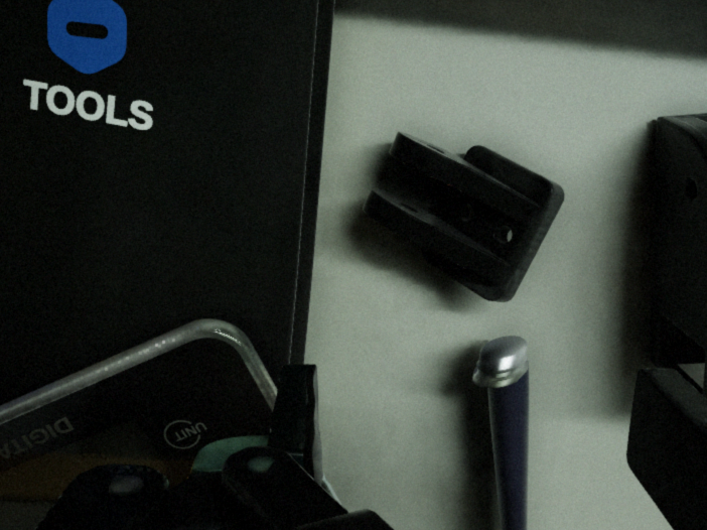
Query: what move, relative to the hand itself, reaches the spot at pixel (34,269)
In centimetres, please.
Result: left by 11.3 cm; up by 0.7 cm; forward by 7.0 cm
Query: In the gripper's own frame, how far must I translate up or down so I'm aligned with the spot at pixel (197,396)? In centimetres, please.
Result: down by 2.9 cm
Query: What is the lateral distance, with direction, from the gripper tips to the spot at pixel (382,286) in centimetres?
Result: left by 1.0 cm
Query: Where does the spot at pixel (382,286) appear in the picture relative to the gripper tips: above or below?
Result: above
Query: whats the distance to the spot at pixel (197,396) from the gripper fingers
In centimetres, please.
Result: approx. 9.6 cm
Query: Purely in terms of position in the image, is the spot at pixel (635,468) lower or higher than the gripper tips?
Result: lower
